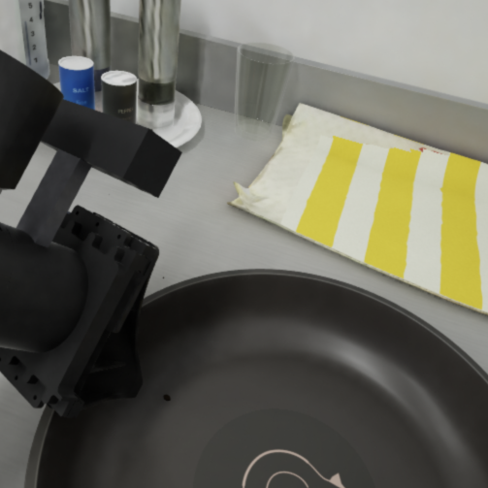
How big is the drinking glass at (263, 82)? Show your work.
Physical size: about 12.9 cm
Edges: (261, 140), (266, 42)
Size in the image = sqrt((266 - 261)^2 + (140 - 42)^2) = 98 px
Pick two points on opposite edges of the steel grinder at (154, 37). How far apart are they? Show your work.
Physical size: about 4.8 cm
Edges: (138, 37), (178, 38)
Size in the image = sqrt((178 - 138)^2 + (38 - 37)^2) = 40 px
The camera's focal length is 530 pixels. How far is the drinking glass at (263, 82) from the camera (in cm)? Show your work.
Distance = focal length * physical size / size in the image = 530 * 12.9 / 98 = 69.8 cm
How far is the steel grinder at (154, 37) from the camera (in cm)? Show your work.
Distance = focal length * physical size / size in the image = 530 * 4.8 / 40 = 63.6 cm
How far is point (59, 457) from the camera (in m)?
0.31
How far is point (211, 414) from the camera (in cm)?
38.4
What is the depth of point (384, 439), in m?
0.39
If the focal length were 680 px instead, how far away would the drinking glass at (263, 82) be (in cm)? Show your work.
Distance = focal length * physical size / size in the image = 680 * 12.9 / 98 = 89.5 cm
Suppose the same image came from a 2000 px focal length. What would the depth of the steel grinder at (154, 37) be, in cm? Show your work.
Distance = focal length * physical size / size in the image = 2000 * 4.8 / 40 = 240.0 cm
